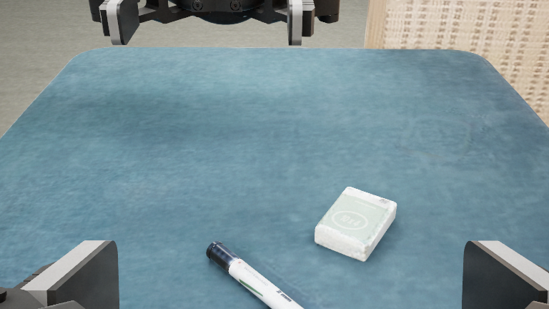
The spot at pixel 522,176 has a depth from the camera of 595 mm.
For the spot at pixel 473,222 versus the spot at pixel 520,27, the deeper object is the spot at pixel 520,27.
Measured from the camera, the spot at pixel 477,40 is 964 mm away.
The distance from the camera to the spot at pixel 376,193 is 567 mm.
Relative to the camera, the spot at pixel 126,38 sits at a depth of 284 mm.
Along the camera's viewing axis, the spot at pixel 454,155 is 633 mm out.
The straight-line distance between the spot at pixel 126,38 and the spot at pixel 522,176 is 478 mm.
